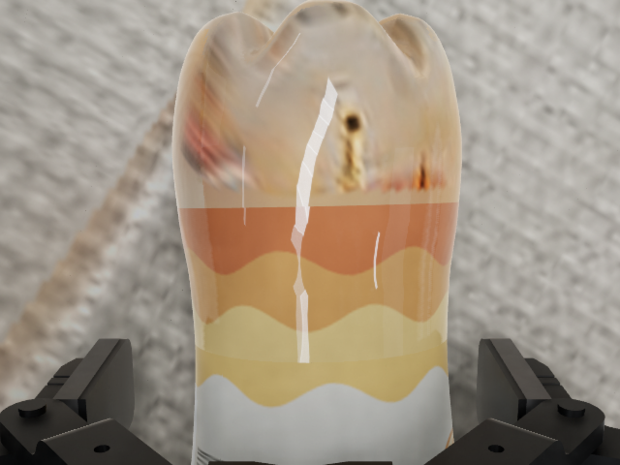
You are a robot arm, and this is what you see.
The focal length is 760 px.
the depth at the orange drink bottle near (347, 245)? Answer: 15.4 centimetres
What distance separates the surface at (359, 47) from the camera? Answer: 15.4 centimetres
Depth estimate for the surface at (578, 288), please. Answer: 22.1 centimetres
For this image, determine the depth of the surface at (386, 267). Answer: 15.8 centimetres
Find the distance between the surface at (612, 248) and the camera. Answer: 22.0 centimetres
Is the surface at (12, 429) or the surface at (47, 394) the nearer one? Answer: the surface at (12, 429)
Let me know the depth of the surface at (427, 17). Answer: 21.8 centimetres
